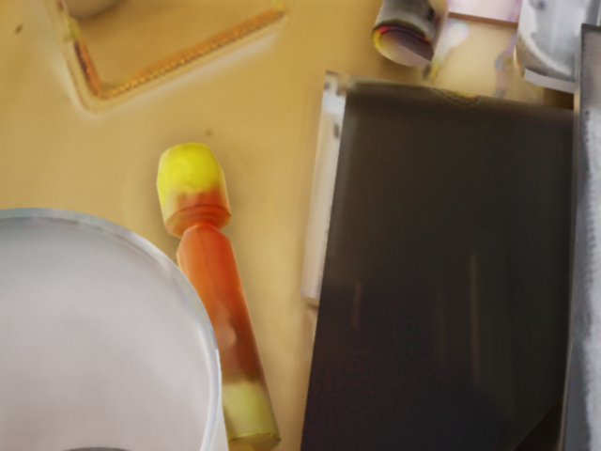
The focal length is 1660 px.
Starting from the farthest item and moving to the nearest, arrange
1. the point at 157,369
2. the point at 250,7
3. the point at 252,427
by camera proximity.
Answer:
the point at 250,7 > the point at 252,427 > the point at 157,369

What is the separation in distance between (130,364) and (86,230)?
50mm

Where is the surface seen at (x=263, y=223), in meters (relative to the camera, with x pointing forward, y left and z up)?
(0.417, 0.009, 0.001)

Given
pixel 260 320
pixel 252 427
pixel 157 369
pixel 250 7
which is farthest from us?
pixel 250 7

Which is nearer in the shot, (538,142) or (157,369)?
(157,369)

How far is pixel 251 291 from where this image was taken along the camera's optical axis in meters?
0.408

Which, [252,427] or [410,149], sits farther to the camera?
[410,149]

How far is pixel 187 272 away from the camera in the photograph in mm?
398

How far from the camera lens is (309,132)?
0.429 m

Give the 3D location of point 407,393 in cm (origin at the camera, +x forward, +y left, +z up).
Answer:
(38.7, -2.5, -3.9)

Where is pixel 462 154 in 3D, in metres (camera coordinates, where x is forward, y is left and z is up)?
(0.416, -0.041, 0.018)

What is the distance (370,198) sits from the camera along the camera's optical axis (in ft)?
1.348

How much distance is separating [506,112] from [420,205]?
3.5cm

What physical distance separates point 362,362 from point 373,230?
35 mm

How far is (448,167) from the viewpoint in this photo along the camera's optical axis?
41.5cm

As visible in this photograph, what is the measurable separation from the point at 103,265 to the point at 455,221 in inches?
4.86

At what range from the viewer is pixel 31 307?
327 millimetres

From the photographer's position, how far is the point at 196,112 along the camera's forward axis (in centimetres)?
43.3

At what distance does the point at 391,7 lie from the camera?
42.3 centimetres

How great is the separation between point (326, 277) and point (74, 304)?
0.298 ft

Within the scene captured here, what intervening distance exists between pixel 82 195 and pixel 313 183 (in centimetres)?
5.9

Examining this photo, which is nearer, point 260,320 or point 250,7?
point 260,320

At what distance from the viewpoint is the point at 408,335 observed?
0.394 metres
